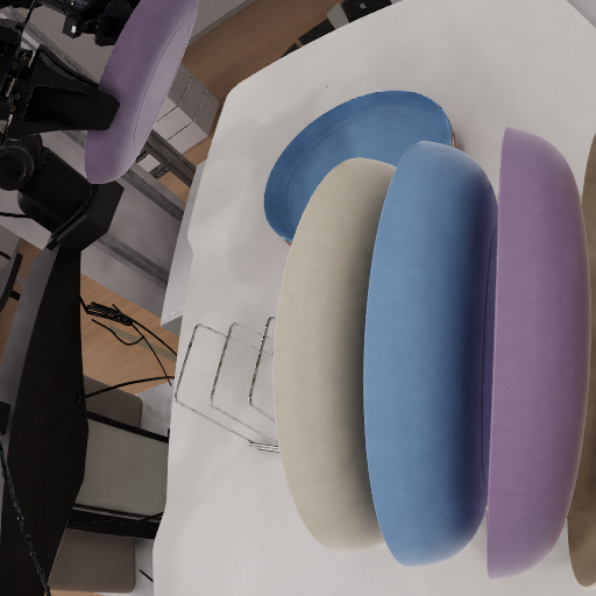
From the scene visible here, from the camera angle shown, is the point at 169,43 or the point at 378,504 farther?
the point at 169,43

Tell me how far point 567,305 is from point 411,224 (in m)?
0.051

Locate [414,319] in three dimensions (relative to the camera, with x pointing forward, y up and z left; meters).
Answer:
(0.118, -0.006, -0.031)

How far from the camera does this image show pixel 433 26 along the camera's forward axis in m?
0.563

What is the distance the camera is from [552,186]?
112 mm

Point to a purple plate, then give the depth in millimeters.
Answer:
(157,22), 272 millimeters

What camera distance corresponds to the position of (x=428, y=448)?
11.7cm

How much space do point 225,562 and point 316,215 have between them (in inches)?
12.85

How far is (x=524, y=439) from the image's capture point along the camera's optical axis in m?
0.095

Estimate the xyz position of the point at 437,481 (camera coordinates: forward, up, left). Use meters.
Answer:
(0.120, -0.054, -0.040)

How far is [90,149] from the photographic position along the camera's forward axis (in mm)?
303

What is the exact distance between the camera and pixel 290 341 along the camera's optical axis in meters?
0.139

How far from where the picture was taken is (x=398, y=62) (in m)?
0.553

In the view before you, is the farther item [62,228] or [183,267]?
[183,267]

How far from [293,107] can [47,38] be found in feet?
4.184

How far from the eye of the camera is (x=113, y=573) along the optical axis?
2.553 ft

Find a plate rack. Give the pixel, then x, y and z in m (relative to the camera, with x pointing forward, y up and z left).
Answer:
[263,447], at (0.369, -0.126, 0.032)

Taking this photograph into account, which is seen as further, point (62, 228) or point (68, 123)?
point (62, 228)

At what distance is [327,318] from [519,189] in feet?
0.227
